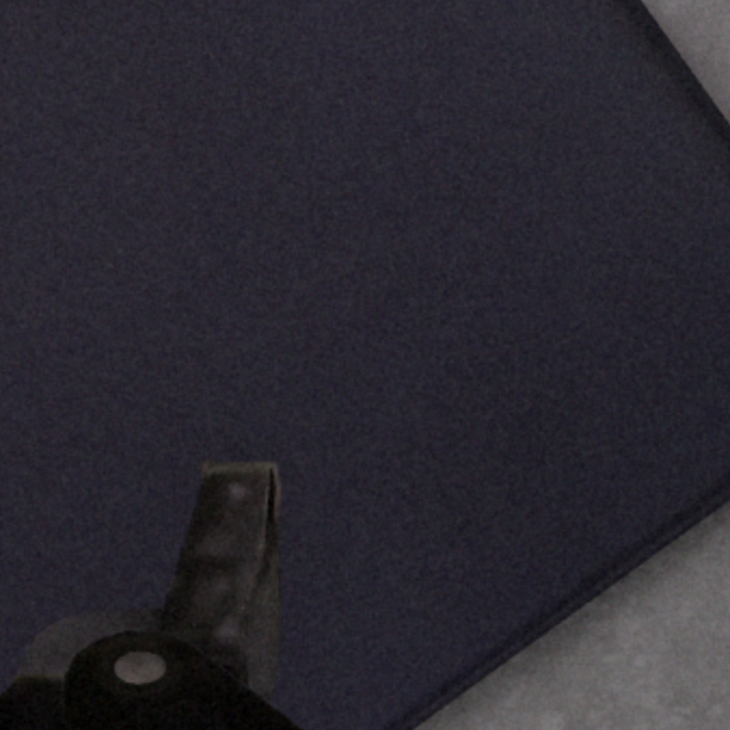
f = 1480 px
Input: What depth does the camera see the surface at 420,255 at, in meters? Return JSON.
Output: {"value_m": 0.260}
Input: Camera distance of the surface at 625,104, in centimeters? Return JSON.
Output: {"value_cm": 25.5}
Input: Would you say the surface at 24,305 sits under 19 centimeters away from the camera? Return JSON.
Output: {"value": false}
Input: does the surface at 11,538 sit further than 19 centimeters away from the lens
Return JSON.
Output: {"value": true}
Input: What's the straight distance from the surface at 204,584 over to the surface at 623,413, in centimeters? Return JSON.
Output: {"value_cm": 15.0}
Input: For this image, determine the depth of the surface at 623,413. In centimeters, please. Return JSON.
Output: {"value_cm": 26.6}
